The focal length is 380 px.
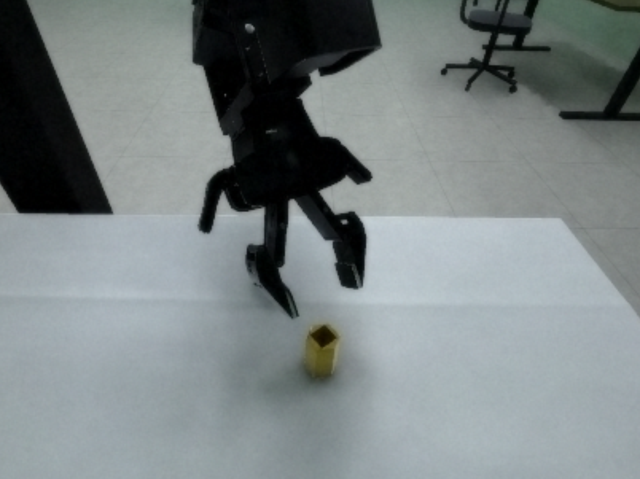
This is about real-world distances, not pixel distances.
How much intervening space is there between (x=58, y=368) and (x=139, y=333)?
0.232ft

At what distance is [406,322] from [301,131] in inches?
9.04

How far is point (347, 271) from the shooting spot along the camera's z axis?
30.6 cm

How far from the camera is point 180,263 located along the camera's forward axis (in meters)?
0.440

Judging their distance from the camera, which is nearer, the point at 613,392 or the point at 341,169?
the point at 341,169

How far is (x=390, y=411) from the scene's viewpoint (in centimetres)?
32.8

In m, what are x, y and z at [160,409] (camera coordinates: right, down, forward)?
(-0.134, 0.143, 0.319)

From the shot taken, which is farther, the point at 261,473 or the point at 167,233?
the point at 167,233

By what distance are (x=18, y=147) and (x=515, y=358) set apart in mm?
1006

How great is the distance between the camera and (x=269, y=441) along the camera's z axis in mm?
305

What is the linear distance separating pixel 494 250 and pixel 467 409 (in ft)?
0.717

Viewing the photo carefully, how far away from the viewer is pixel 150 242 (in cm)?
46.2

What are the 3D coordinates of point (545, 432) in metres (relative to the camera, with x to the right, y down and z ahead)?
(0.187, 0.160, 0.322)

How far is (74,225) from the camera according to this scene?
0.479 metres

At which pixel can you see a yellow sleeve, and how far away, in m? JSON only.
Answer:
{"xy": [316, 360], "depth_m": 0.322}

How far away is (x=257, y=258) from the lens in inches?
10.42

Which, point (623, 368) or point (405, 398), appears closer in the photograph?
point (405, 398)

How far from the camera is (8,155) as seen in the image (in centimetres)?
82.7
